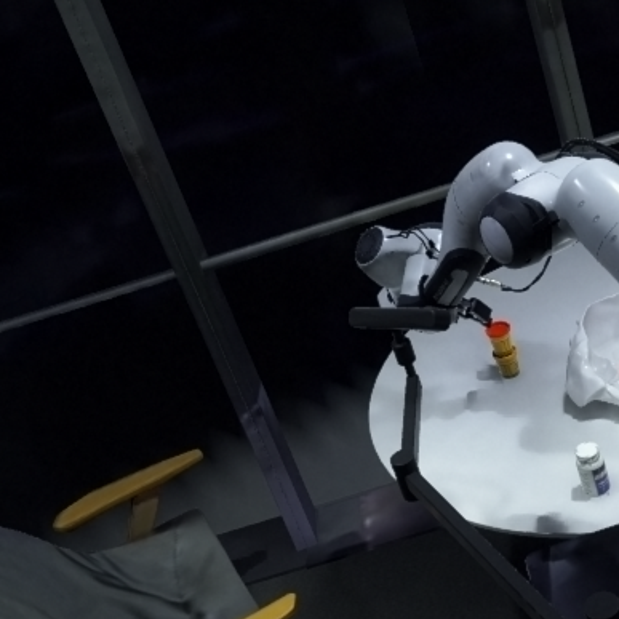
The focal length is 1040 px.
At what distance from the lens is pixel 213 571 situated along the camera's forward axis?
2454 mm

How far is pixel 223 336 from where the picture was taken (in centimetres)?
271.5

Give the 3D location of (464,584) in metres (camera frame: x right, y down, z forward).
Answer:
(0.399, 0.698, 2.692)

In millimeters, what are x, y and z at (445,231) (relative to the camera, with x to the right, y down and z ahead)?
(203, -117, 1543)

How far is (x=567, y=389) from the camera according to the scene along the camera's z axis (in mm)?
1903

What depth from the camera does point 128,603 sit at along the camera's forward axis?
246.1 centimetres

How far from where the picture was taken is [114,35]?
252.5 cm

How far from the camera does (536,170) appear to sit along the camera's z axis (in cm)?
139.3

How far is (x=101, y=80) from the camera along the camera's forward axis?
240.8cm

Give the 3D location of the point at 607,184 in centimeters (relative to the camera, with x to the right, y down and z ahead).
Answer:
(36.1, -15.1, 122.9)

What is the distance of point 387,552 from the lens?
9.520 ft

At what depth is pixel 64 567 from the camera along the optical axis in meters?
2.519
